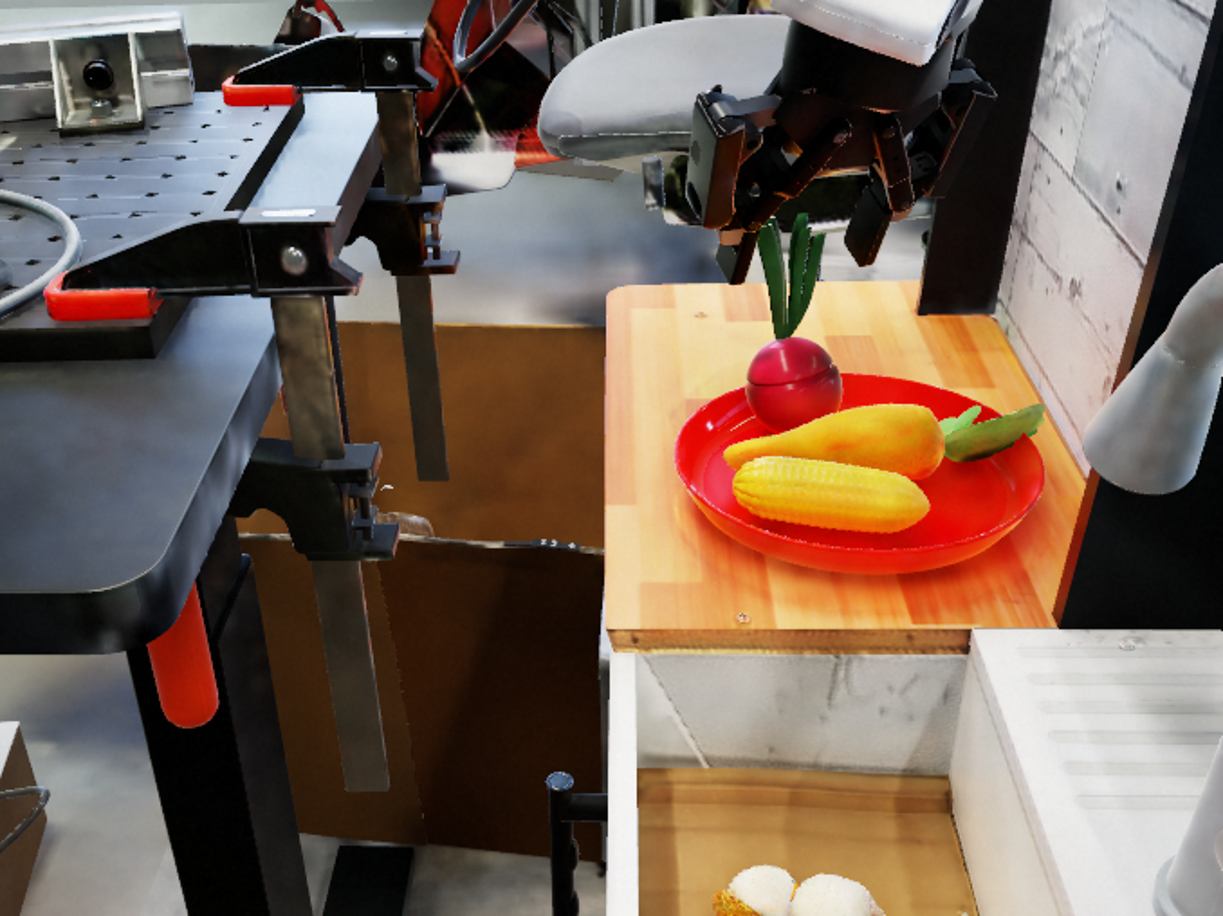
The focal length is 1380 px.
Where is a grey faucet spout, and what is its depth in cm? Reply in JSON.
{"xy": [1157, 453], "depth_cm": 45.6}
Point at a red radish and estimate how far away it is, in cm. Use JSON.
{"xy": [801, 370], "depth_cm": 72.1}
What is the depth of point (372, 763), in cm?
59.2
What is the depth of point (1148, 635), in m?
0.60
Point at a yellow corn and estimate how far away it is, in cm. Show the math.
Position in the image: (810, 489)
Opposite edges: (732, 484), (928, 506)
Size in pixels = sqrt((928 - 732)**2 + (506 - 484)**2) = 197 px
Actual size ~ 9.2 cm
Distance from the camera = focal length * actual size / size in pixels = 1380 * 9.2 / 197 = 64.4 cm
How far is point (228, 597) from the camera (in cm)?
71.5
